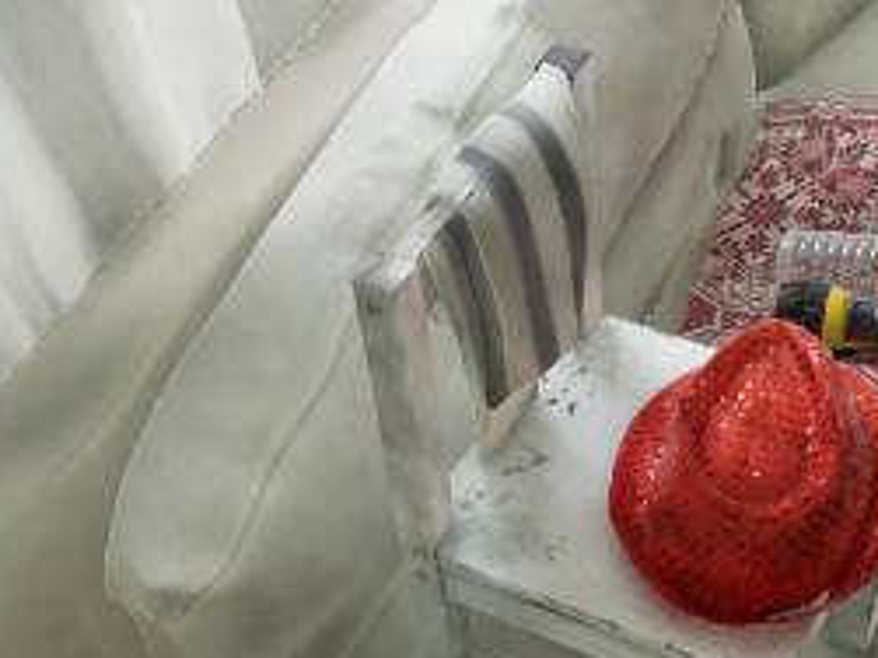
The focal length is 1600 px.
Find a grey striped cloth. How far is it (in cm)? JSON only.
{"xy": [515, 215], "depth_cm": 100.4}
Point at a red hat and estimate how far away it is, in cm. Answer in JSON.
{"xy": [701, 481], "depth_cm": 102.2}
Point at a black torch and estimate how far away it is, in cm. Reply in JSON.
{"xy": [795, 299], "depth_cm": 138.0}
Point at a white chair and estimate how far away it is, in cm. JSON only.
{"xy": [557, 551], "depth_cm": 109.9}
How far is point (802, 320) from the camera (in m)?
1.37
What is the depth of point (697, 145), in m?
1.58
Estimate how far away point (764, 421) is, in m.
1.04
